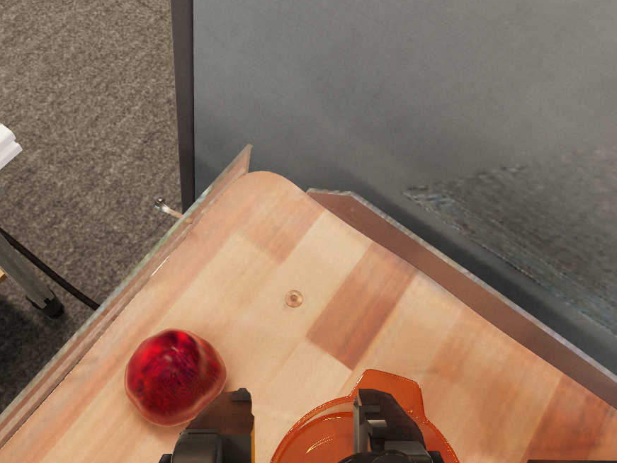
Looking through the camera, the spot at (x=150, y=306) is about 289 millimetres away.
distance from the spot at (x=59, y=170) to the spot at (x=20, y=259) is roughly 302 millimetres
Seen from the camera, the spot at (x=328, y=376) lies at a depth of 290 millimetres.
